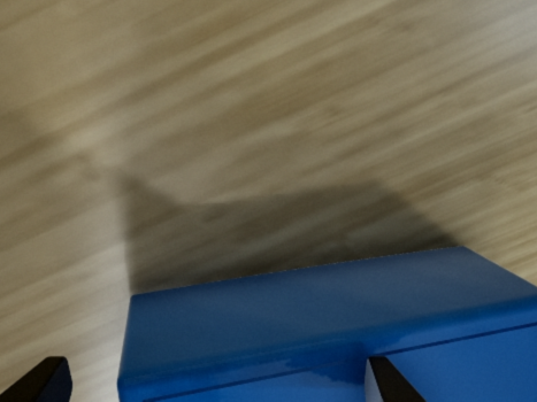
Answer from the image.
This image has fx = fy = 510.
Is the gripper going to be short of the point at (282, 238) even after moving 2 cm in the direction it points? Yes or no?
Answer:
Yes
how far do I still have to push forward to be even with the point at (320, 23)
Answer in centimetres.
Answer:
About 2.8 cm
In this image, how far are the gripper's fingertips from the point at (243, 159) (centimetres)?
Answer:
About 5.2 cm
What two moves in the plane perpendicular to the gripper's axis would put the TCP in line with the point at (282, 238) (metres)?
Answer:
0.016 m to the right; 0.013 m up
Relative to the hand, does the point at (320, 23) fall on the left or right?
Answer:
Right
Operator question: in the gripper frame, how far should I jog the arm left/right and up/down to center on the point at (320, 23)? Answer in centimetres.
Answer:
2.3 cm to the right; 7.5 cm up
